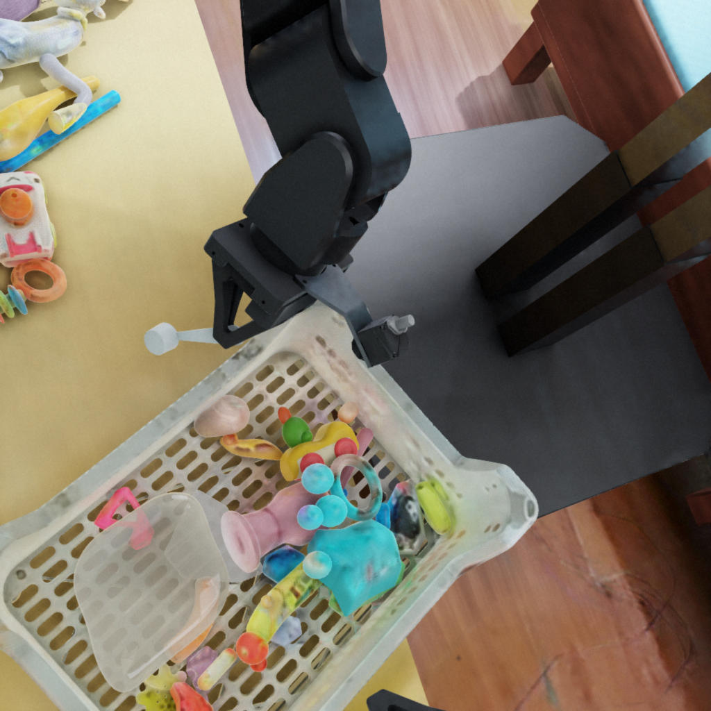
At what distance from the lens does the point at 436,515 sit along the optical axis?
78.0 centimetres

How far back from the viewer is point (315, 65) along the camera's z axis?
466mm

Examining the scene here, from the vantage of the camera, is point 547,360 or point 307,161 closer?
point 307,161

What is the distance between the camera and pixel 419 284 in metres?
1.204

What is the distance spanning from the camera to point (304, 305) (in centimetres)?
56.8

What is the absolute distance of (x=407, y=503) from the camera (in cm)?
77.0

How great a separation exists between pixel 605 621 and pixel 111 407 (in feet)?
3.310

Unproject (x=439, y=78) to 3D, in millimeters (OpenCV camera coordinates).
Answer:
(170, -556, 1648)

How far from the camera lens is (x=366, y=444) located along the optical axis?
78.4 cm

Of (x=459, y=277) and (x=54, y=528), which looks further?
(x=459, y=277)

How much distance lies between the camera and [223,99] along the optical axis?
90.1 centimetres

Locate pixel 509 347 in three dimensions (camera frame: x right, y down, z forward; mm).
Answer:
(227, -12, 1209)

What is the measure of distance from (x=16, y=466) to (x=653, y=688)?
115.6cm

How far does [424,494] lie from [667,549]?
2.952 feet

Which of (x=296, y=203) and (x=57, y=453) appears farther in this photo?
(x=57, y=453)

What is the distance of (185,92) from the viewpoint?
0.888 metres

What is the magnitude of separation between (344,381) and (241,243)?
0.920 ft
